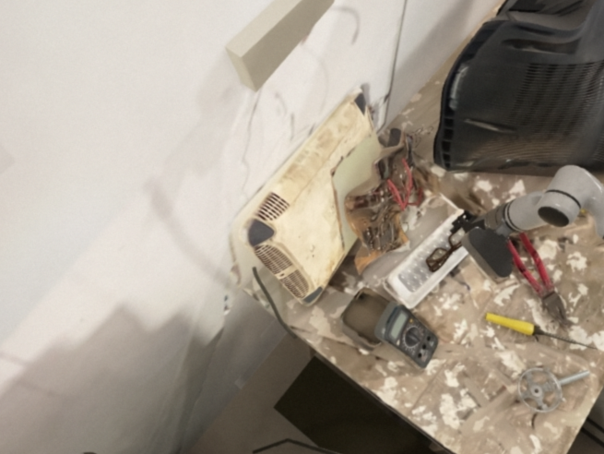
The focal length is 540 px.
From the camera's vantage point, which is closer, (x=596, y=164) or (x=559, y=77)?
(x=559, y=77)

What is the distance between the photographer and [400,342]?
1.01 meters

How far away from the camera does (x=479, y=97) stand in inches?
39.19

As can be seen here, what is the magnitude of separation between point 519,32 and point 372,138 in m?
0.34

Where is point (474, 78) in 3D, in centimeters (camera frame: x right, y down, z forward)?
(31.3, -26.8, 96.6)

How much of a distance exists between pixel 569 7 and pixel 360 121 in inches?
15.29

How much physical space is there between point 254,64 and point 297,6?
83 mm

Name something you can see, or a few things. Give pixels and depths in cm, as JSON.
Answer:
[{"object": "red handled pliers", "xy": [554, 303], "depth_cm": 110.5}, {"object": "grey multimeter", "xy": [412, 336], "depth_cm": 102.1}, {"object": "yellow soldering iron", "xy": [525, 329], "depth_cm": 107.9}, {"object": "cream appliance", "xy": [308, 215], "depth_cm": 99.7}, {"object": "brown eyeglasses", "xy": [439, 256], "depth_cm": 111.3}, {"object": "brown circuit board", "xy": [379, 202], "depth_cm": 108.2}]

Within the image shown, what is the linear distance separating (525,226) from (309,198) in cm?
37.4

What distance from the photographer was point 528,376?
1.04m

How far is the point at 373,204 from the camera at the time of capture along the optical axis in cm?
107.5

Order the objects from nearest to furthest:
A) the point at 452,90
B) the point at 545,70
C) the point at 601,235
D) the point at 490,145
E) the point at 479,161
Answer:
the point at 601,235 → the point at 545,70 → the point at 452,90 → the point at 490,145 → the point at 479,161

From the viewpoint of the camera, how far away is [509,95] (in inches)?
38.22

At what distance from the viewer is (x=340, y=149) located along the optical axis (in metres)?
1.00

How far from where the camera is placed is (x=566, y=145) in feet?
3.56

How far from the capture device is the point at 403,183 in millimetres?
1119

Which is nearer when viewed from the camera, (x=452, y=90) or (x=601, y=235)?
(x=601, y=235)

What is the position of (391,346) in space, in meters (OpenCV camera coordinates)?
(0.169, 0.225, 1.012)
